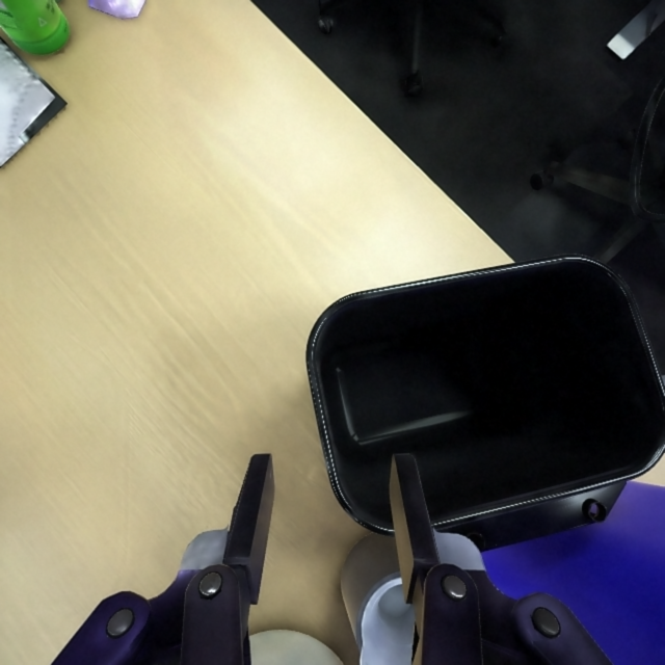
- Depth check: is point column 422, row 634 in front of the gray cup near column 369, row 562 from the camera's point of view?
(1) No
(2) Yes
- 2
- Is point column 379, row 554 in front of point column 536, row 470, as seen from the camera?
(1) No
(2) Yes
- 1
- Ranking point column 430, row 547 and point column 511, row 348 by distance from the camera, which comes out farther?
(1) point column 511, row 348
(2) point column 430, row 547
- 1
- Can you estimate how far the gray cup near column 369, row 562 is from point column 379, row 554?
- 1.2 cm
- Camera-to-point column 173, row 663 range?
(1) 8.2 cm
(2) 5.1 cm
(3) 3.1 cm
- 1
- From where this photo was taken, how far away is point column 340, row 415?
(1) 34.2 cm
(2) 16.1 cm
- 1
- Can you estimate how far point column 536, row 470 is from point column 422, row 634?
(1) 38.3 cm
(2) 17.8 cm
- 2
